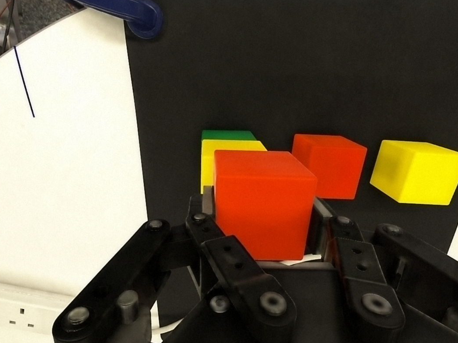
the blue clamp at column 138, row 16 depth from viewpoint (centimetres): 21.3
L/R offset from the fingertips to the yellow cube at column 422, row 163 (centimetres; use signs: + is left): -16.2
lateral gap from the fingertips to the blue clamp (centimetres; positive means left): 8.3
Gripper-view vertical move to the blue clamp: up
